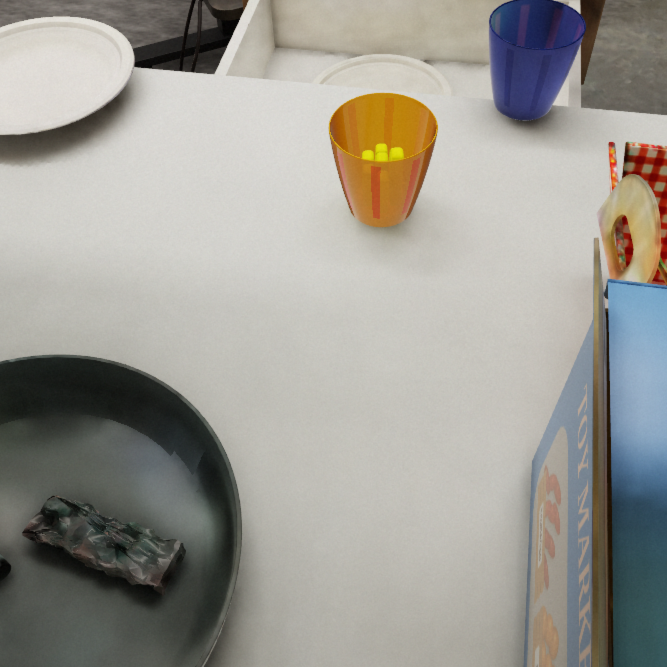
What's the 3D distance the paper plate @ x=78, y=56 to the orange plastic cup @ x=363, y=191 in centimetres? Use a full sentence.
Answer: The direct distance between the paper plate @ x=78, y=56 and the orange plastic cup @ x=363, y=191 works out to 35.7 cm.
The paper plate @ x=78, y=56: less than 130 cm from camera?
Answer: Yep.
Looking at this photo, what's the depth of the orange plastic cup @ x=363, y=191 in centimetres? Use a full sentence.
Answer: The orange plastic cup @ x=363, y=191 appears at a camera distance of 57.4 cm.
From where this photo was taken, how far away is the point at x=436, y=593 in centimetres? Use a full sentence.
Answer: The distance from the camera to the point at x=436, y=593 is 44.2 cm.
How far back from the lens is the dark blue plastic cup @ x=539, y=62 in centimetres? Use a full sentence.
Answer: Measured from the camera, the dark blue plastic cup @ x=539, y=62 is 62.5 cm away.
